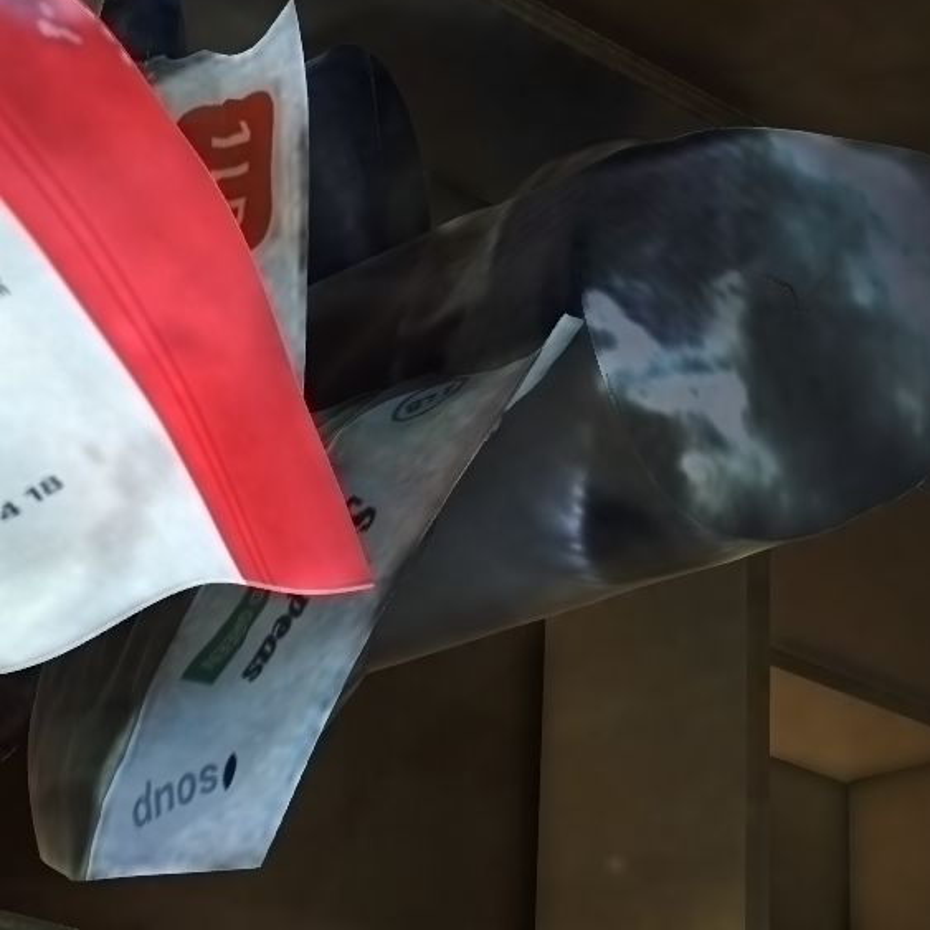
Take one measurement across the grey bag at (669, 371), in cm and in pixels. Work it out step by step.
Physical span ≈ 11.0 cm
Endpoints: (604, 157), (728, 561)
Span in the image = √((728 - 604)² + (561 - 157)²) = 423 px
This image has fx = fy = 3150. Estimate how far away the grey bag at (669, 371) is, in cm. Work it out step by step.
Depth = focal length × physical span / span in the image = 3150 × 11.0 / 423 = 81.9 cm
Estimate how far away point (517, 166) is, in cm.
103.9
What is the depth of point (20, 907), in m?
0.848
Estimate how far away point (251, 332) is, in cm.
58.2
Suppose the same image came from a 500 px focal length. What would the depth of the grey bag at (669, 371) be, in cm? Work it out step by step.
Depth = focal length × physical span / span in the image = 500 × 11.0 / 423 = 13.0 cm
